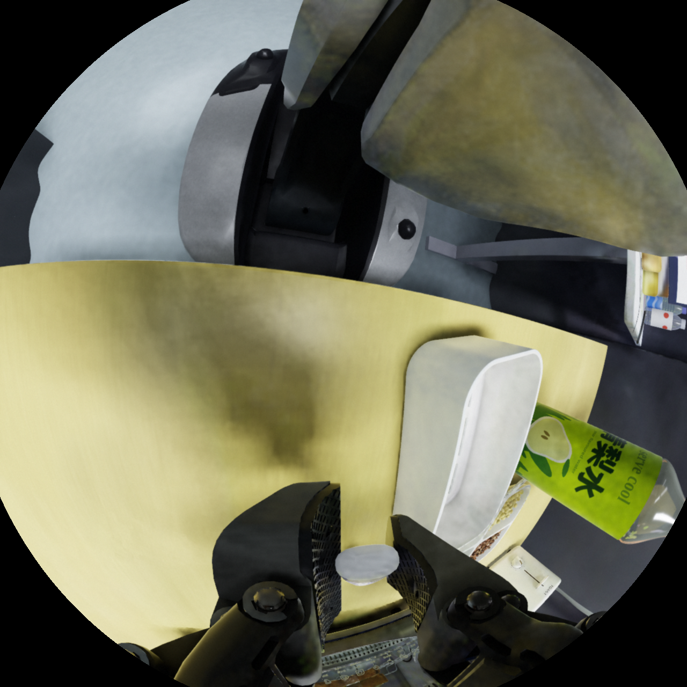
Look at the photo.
(1) I want to know how far the white rectangular container seen at (460, 486) is from the camera. Report lengths in cm.
Solution: 18.4 cm
(2) Does pixel (270, 323) sit beyond the 20 cm mark from the camera? Reply YES or NO.
Solution: NO
(3) Could you work out the distance between pixel (395, 506) and the white rectangular container seen at (460, 486)? Report lengths in cm.
Solution: 6.8 cm
(4) Which is closest to the camera between pixel (388, 503) and pixel (359, 340)?
Solution: pixel (359, 340)
